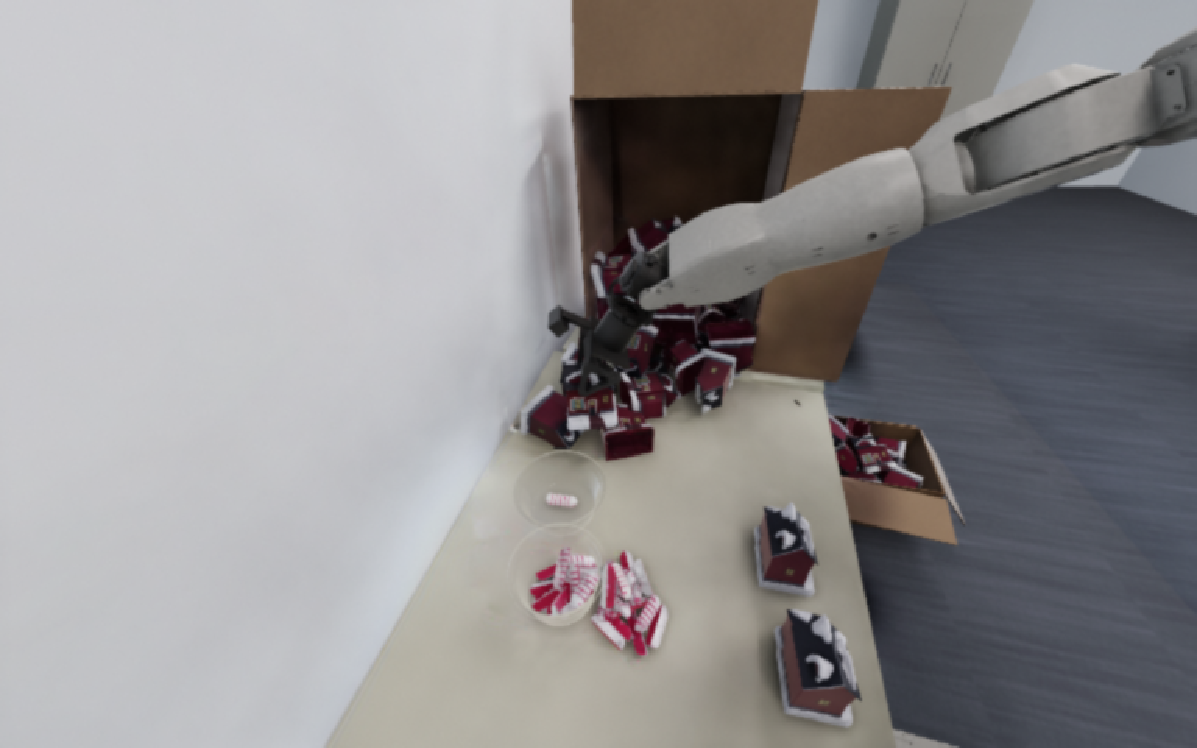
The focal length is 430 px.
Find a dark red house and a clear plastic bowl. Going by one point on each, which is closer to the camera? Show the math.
Dark red house: pixel (617, 446), depth ≈ 79.8 cm
Clear plastic bowl: pixel (550, 535), depth ≈ 60.6 cm
Compare the depths: 60.6 < 79.8
Closer: clear plastic bowl
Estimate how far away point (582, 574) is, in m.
0.564
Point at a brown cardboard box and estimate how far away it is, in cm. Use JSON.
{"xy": [898, 508], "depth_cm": 123.8}
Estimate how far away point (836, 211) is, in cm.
47.0
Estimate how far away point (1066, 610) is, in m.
1.206
